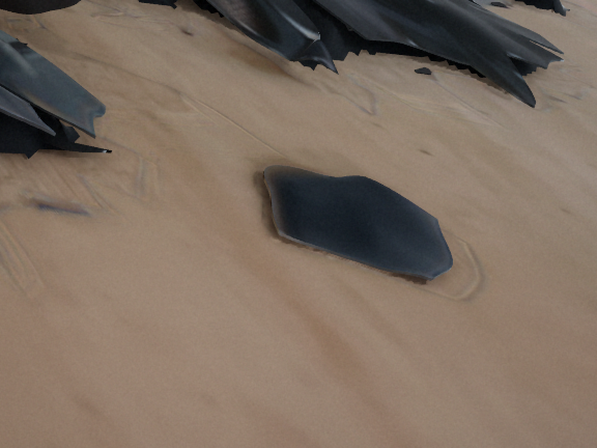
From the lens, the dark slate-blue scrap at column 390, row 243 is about 0.58 m away.
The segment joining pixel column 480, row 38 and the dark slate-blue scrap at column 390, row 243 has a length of 0.30 m.
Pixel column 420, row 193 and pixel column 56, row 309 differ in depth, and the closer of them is pixel column 56, row 309.
